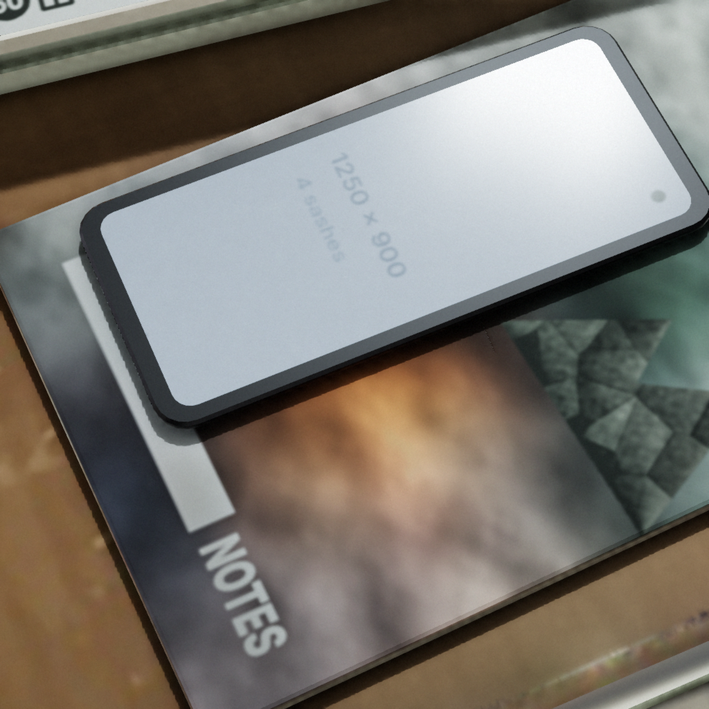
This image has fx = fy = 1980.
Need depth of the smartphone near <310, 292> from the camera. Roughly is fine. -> 0.60 metres.
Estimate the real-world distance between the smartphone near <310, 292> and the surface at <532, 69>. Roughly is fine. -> 0.11 metres.
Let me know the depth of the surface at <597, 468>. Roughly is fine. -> 0.57 metres.
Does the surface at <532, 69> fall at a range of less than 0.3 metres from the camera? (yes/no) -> No.
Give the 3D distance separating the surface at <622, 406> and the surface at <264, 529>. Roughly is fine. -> 0.11 metres.
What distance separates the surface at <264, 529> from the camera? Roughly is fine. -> 0.57 metres.
